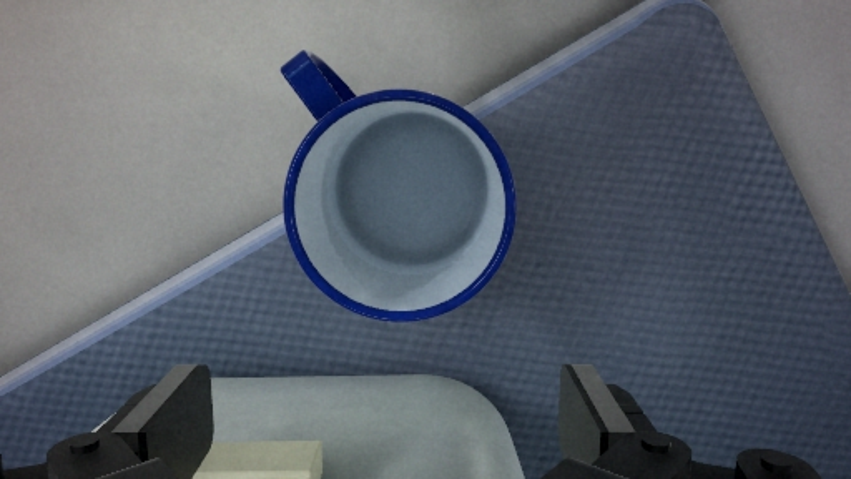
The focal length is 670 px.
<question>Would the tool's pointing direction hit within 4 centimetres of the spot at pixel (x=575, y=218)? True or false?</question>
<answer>false</answer>
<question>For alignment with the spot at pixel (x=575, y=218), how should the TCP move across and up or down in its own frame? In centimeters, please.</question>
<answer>right 7.7 centimetres; up 2.2 centimetres</answer>
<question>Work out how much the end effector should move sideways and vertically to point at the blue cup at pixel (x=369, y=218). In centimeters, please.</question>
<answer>left 1.5 centimetres; up 2.2 centimetres</answer>
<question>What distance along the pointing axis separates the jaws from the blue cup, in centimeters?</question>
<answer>around 13.2 centimetres</answer>
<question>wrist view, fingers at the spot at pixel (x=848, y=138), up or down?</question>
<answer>up</answer>
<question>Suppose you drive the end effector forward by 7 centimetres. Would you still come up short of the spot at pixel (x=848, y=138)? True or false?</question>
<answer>true</answer>
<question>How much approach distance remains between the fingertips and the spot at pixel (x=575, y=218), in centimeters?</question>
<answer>around 13.4 centimetres</answer>
